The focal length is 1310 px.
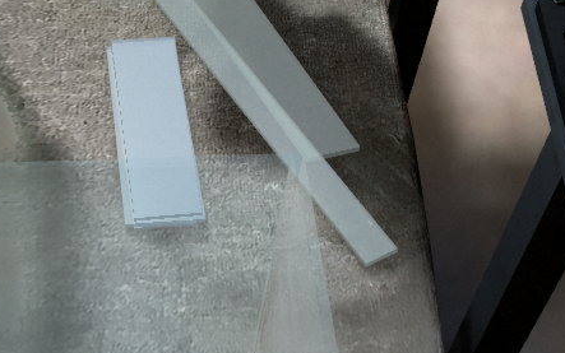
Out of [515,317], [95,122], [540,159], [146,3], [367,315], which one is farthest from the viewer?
[515,317]

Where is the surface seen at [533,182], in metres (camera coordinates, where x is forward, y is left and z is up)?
(1.016, -0.194, -0.005)

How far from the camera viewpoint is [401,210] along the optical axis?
85.3 centimetres

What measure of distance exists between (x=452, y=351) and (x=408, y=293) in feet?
1.462

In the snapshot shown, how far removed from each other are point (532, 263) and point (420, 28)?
1.682 feet

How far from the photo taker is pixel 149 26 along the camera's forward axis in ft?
3.022

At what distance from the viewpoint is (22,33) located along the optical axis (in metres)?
0.903

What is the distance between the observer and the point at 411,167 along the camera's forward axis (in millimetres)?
875

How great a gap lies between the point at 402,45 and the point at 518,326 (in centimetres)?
48.4

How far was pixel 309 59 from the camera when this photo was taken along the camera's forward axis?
0.920 metres

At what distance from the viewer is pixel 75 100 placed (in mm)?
875

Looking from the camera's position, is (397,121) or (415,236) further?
(397,121)

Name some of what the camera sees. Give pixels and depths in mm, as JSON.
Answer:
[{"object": "long translucent strip", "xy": [277, 134], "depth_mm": 866}]

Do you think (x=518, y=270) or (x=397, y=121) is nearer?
(x=397, y=121)

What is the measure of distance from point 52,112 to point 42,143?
26 mm

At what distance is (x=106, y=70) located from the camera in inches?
35.15

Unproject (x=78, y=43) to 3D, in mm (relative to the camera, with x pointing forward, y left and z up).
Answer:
(904, 141, 92)

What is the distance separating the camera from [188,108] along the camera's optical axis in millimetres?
881
